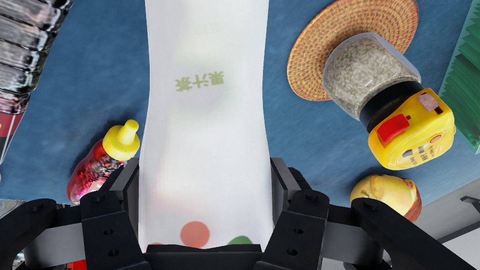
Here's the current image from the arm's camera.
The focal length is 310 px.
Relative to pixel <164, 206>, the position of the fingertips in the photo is higher.
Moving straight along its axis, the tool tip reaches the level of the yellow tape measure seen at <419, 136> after 4.6 inches.
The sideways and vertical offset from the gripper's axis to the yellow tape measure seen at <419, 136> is 7.2 inches to the right and 0.6 inches down.
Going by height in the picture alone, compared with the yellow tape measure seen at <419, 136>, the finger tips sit lower.
